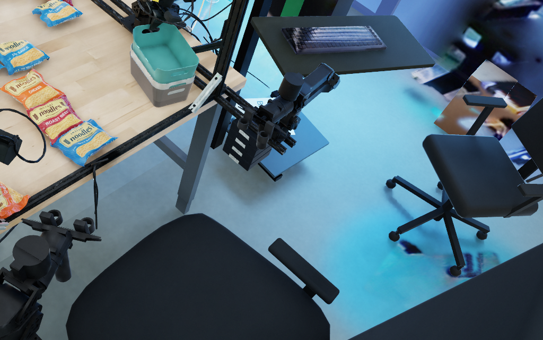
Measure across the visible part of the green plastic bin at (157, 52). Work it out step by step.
Real size ≈ 20.9 cm
Edges: (145, 25), (183, 79)
Size in pixels = √((183 - 145)² + (79 - 25)²) = 66 px
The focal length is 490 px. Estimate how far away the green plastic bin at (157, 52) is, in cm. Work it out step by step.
Distance = focal length × real size / size in pixels = 490 × 20.9 / 66 = 155.2 cm
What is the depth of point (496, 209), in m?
2.284
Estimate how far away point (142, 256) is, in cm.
142.4
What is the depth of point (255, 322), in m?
1.383
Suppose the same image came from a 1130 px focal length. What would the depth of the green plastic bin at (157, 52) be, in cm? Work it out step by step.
Distance = focal length × real size / size in pixels = 1130 × 20.9 / 66 = 357.8 cm
